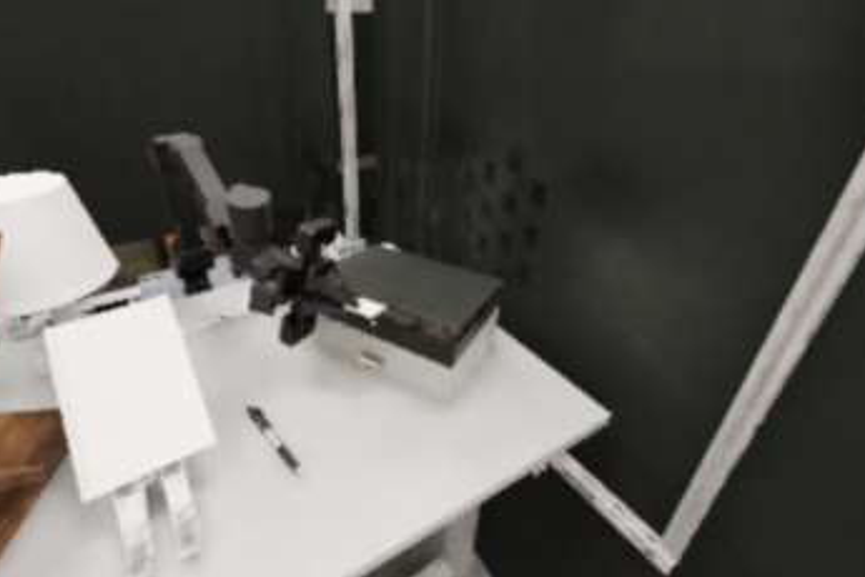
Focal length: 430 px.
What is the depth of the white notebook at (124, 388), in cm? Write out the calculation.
True span ≈ 18.7 cm
Edges: (103, 314), (150, 473)
Apparent span = √((150 − 103)² + (473 − 314)²) = 166 px
Distance = focal length × true span ÷ apparent span = 430 × 18.7 ÷ 166 = 48.4 cm
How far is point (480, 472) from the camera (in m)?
0.511
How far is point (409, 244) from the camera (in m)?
1.481
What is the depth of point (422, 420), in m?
0.581
